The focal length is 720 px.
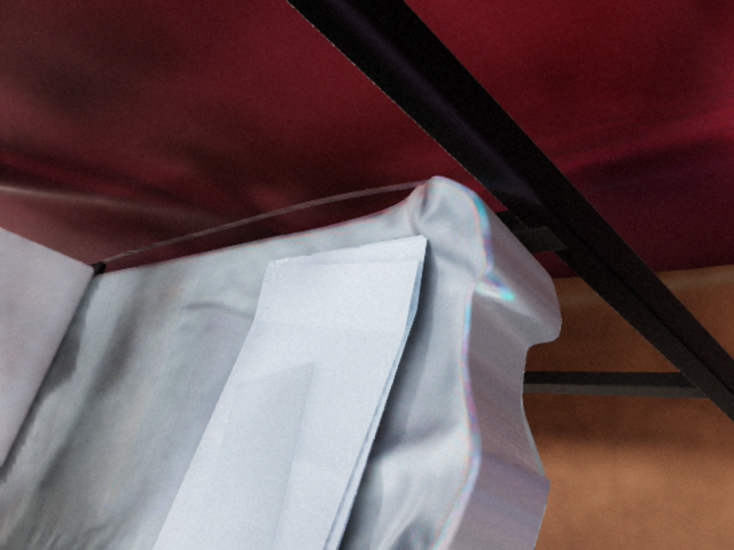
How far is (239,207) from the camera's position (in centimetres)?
113.8

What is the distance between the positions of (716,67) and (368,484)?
42.0 centimetres

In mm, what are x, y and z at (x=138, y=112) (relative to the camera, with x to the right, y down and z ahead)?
(-306, -217, 958)

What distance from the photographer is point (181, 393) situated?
0.673 m

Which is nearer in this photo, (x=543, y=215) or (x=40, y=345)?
(x=543, y=215)

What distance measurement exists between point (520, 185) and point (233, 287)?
35.1 cm

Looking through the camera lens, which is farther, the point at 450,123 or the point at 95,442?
the point at 95,442

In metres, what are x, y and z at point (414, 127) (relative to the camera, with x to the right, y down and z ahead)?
(0.051, -0.159, 0.775)

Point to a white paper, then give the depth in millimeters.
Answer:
(340, 304), 533 millimeters

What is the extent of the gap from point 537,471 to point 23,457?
670mm

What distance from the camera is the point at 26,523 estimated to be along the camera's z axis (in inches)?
30.14

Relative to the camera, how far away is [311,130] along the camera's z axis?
854 mm

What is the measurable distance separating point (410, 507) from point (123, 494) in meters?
0.357

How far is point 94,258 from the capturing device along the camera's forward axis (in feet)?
4.916

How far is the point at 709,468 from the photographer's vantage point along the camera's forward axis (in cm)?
74.7

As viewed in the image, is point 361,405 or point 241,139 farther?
point 241,139

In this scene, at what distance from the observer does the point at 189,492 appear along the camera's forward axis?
1.893ft

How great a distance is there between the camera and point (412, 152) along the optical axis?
2.703 feet
